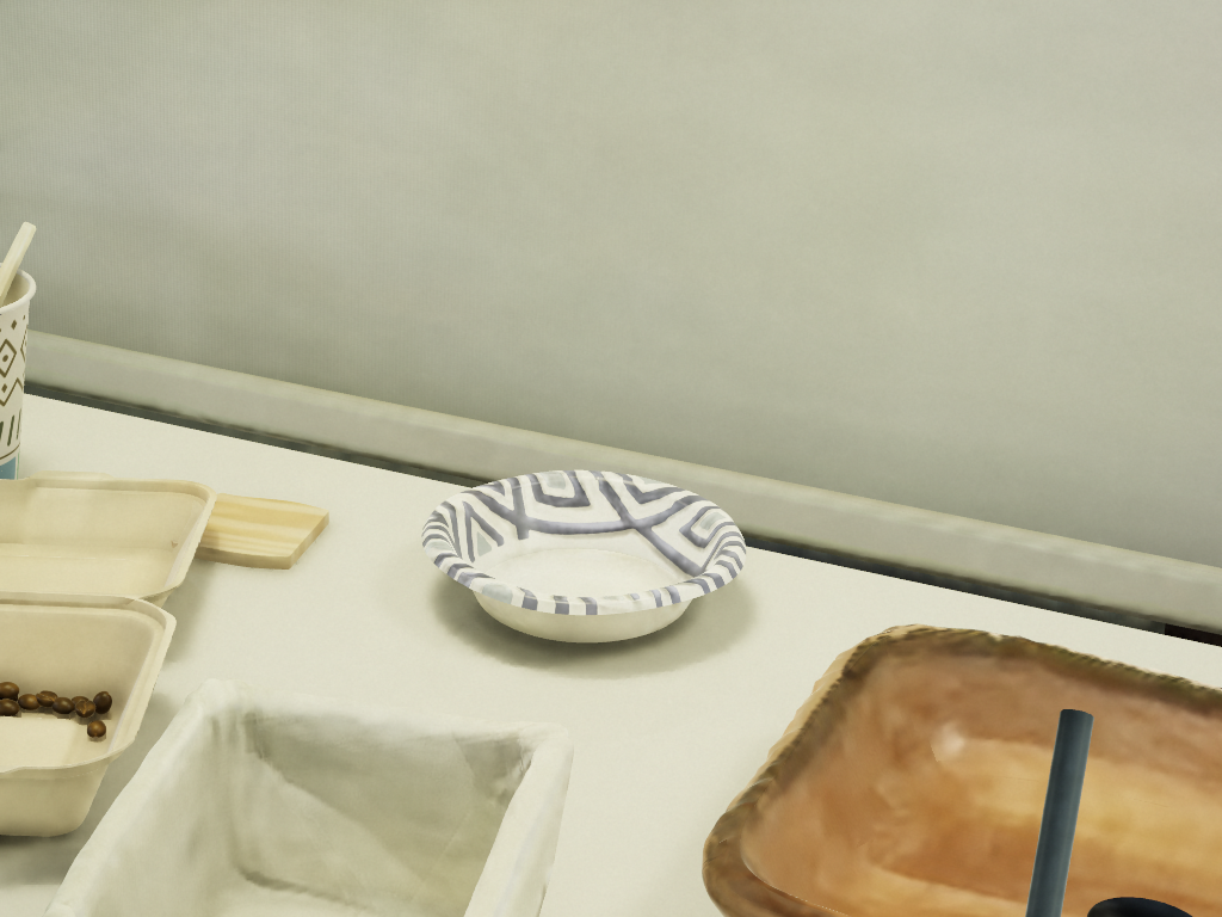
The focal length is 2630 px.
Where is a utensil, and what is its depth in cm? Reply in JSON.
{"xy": [5, 279], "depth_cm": 130.9}
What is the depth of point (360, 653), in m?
1.199
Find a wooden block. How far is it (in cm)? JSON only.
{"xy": [261, 530], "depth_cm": 129.8}
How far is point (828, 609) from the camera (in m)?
1.260
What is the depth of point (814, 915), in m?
0.901
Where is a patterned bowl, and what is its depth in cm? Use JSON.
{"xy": [532, 548], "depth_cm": 129.2}
